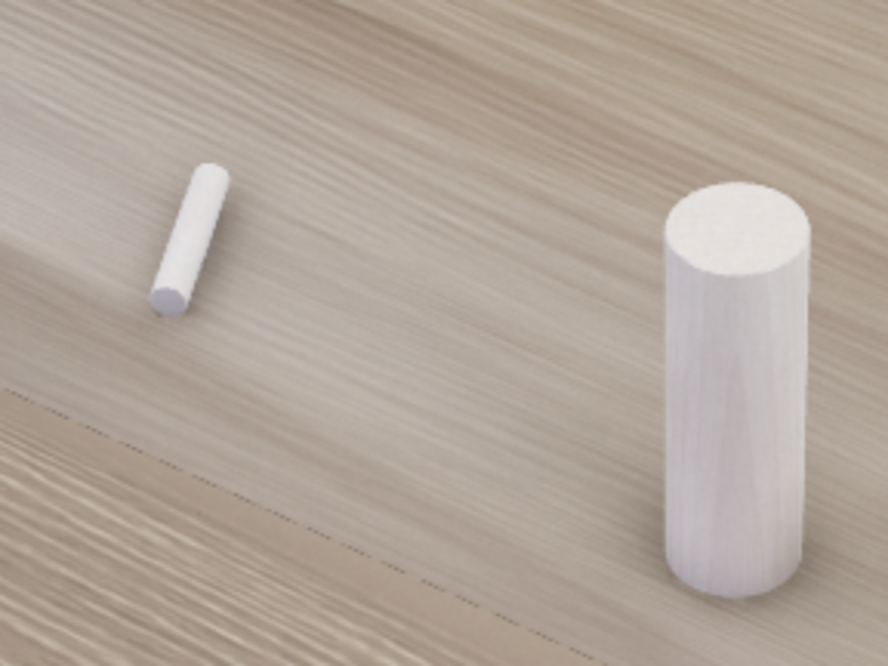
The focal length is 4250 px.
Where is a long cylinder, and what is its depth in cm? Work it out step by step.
Pixel: (744, 294)
Endpoints: (666, 390), (804, 390)
Apparent size = 804 - 666 = 138 px
Actual size: about 2.9 cm
Depth = focal length * actual size / apparent size = 4250 * 2.9 / 138 = 89.3 cm
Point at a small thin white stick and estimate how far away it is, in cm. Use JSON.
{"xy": [195, 232], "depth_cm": 100.3}
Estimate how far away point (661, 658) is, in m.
0.901
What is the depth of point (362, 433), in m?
0.959
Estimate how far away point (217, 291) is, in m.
1.000
